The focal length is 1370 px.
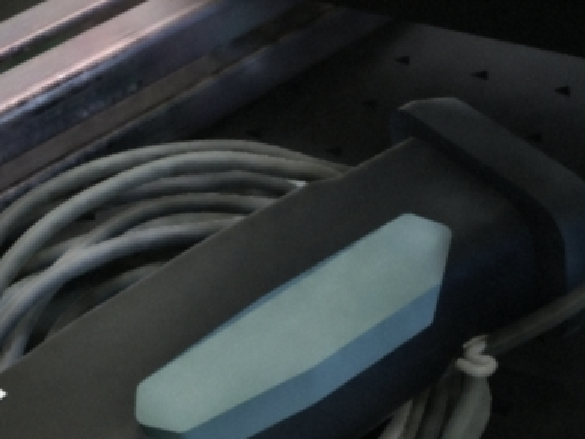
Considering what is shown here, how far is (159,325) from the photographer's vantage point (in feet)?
0.88

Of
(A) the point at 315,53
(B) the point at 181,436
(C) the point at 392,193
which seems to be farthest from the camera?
(A) the point at 315,53

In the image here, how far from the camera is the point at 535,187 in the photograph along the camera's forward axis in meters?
0.28

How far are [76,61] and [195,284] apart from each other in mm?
106

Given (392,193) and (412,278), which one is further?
(392,193)

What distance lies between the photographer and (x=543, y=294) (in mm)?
293

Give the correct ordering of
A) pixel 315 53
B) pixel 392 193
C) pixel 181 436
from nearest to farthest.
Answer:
pixel 181 436 < pixel 392 193 < pixel 315 53

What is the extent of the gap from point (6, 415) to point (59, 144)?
13.1 centimetres

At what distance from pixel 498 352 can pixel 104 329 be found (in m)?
0.08

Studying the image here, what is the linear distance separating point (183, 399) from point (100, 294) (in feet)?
0.28

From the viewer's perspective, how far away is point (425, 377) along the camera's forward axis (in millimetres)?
285

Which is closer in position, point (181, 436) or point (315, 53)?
point (181, 436)

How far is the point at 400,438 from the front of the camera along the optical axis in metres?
0.28

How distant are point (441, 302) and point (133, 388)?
2.55 inches

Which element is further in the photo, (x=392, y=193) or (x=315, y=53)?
(x=315, y=53)

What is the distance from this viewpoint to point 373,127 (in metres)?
0.40

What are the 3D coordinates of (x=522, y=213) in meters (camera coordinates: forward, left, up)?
(0.283, -0.048, 0.001)

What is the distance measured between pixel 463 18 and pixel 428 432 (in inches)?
4.53

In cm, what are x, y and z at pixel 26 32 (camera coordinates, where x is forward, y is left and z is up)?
(37.3, 7.2, 5.1)

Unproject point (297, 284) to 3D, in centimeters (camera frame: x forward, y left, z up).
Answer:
(26.5, -0.1, -1.3)

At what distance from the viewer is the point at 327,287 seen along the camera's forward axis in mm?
264

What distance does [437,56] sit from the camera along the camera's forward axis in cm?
42.4

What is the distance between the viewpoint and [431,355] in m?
0.28
